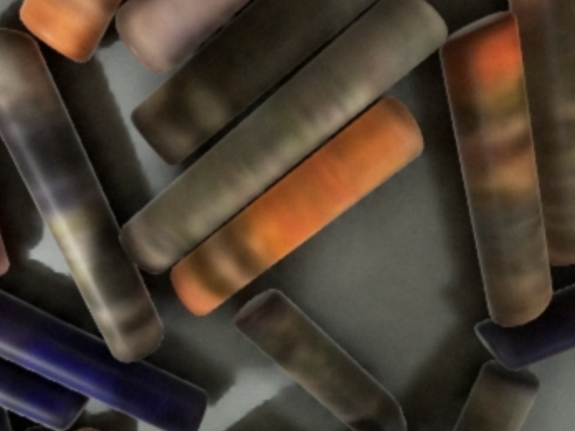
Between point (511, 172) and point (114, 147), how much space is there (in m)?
0.050

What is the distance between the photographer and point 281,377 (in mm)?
75

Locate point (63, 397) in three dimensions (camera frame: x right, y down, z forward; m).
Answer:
(-0.033, 0.027, 0.066)

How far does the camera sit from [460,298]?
7.3 cm

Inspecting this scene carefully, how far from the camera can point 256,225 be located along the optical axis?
0.060 metres

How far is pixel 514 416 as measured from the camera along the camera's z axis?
0.069 metres

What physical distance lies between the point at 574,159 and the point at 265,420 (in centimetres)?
5.9

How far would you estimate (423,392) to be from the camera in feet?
0.254

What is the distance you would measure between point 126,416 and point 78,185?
4.2cm

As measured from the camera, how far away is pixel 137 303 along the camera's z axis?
63mm

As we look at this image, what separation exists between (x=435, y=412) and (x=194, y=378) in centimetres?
4.1

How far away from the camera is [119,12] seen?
0.053 m

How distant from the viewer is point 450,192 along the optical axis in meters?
0.068

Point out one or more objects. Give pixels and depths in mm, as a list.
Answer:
- blue crayon (50, 336): 64 mm

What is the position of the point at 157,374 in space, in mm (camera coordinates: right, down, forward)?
(-20, 24, 69)
